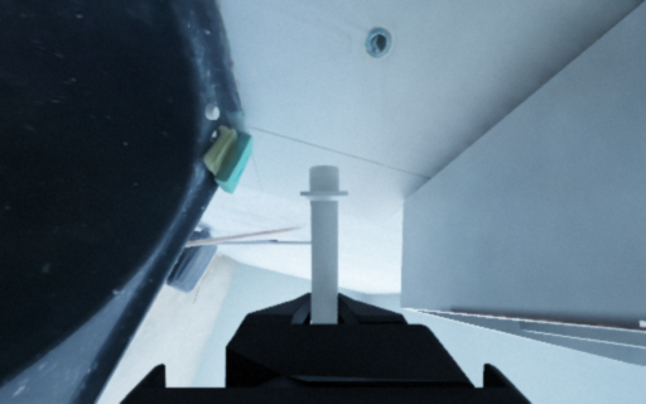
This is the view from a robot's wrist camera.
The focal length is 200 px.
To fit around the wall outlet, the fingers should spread 39 millimetres.
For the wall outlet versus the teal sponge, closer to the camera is the wall outlet.
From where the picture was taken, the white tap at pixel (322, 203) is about 124 millimetres away.
